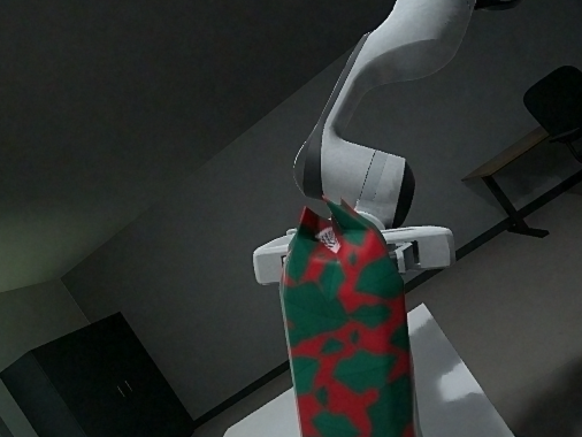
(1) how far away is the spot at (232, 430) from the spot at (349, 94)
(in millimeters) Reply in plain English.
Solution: The estimated distance from the spot at (232, 430) to the spot at (349, 94) is 1050mm.
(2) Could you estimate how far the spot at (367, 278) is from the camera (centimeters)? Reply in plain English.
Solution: In camera coordinates, the spot at (367, 278) has a depth of 15.3cm.
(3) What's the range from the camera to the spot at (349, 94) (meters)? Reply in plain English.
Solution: The depth of the spot at (349, 94) is 0.402m.
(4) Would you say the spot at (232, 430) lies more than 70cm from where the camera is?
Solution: yes
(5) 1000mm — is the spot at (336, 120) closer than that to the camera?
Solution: yes
